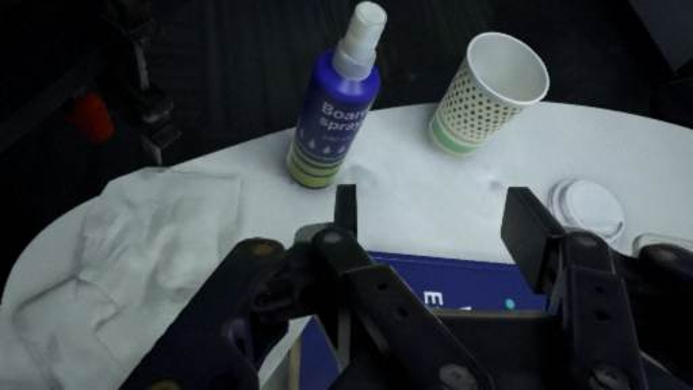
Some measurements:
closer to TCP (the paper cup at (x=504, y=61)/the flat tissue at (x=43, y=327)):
the flat tissue
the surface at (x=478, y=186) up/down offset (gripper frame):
down by 125 mm
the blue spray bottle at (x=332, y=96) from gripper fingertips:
171 mm
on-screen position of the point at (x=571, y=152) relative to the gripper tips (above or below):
above
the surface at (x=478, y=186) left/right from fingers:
right by 111 mm
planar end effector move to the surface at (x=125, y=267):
left by 202 mm, down by 121 mm
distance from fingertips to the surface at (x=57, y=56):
239 mm
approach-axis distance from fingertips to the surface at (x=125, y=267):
134 mm
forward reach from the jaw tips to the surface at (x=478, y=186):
297 mm
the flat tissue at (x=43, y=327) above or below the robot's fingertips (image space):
below
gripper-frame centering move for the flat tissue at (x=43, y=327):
left by 245 mm, down by 143 mm
